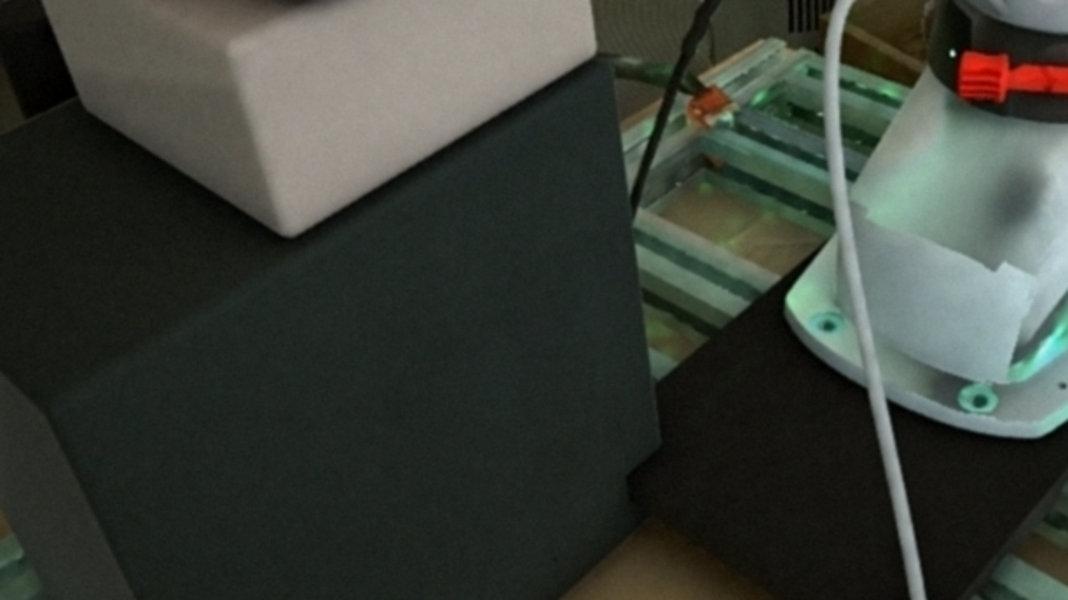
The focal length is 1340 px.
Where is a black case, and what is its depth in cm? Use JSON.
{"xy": [262, 459], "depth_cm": 41.1}
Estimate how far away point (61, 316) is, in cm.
38.1
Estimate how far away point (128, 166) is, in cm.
44.4
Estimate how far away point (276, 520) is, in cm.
42.4
